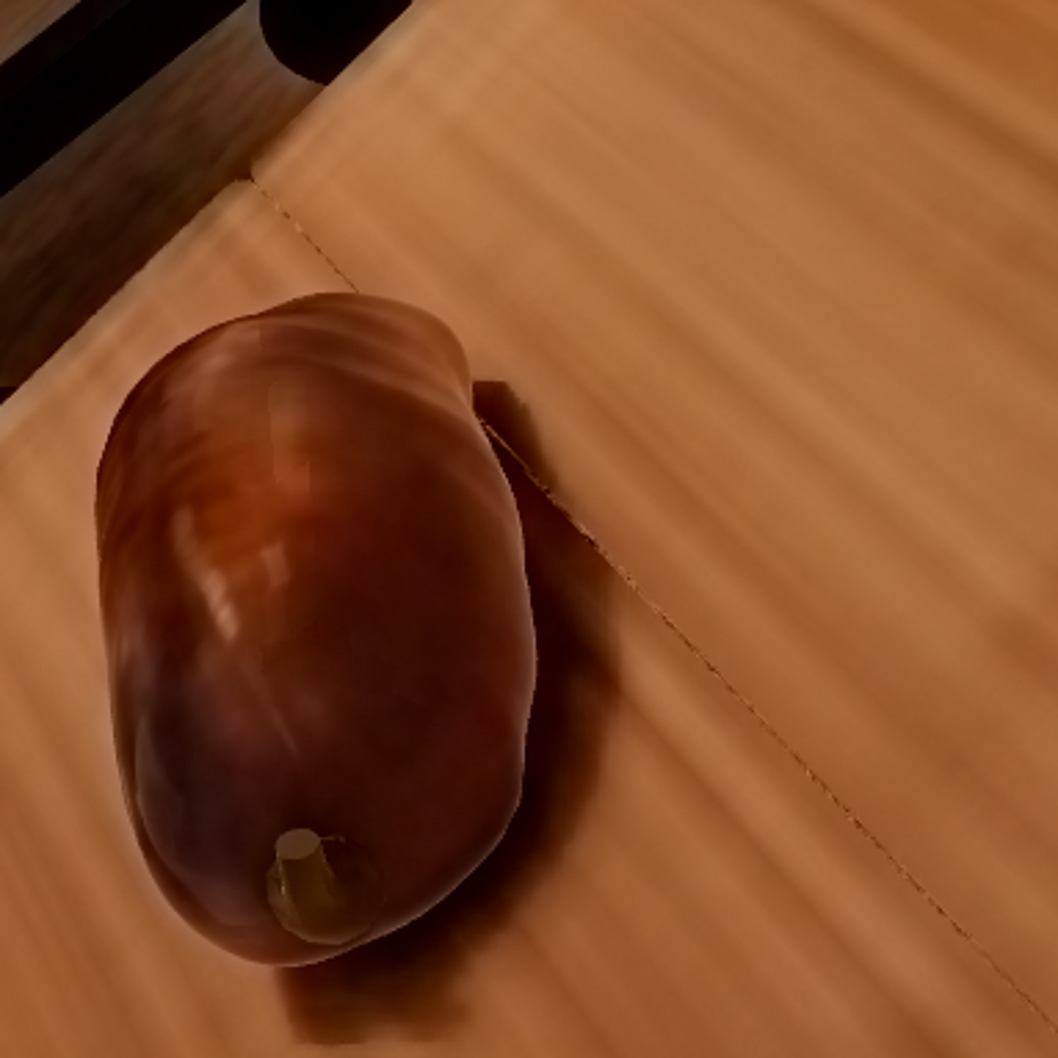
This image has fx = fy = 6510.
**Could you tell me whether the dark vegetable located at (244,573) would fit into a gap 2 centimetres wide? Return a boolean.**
false

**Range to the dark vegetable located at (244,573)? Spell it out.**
sixty-seven centimetres

